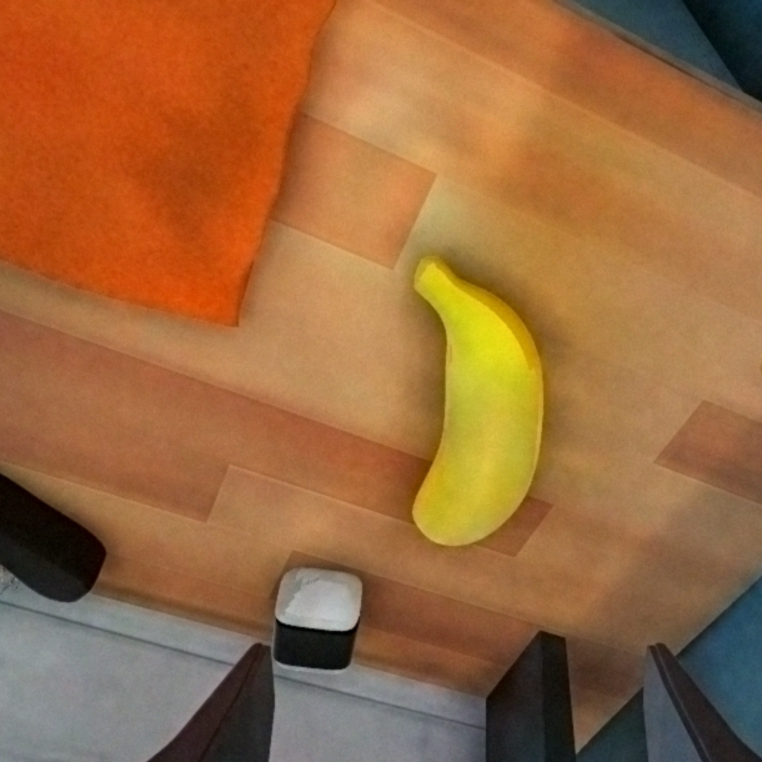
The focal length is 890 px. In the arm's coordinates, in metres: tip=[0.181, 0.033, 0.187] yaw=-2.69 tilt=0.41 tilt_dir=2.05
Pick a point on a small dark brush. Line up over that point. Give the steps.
Small dark brush: at (35, 559)
Where the gripper would land: (458, 288)
Gap right in the image ≈ -0.141 m
Gap up in the image ≈ -0.094 m
Image right, in the arm's axes = (cos(yaw), sin(yaw)) = (cos(-2.69), sin(-2.69)) = (-0.900, -0.436)
Image up, in the arm's axes = (-sin(yaw), cos(yaw)) = (0.436, -0.900)
Move = gap right × image right + gap up × image up = -0.141 × (-0.900, -0.436) + (-0.094) × (0.436, -0.900) = (0.086, 0.146) m
New position = tip + move = (0.181, 0.033) + (0.086, 0.146) = (0.267, 0.179) m
Distance to move = √(0.086² + 0.146²) = 0.169 m
Lined up already (within 0.02 m)? 0.169 ≥ 0.02, so no
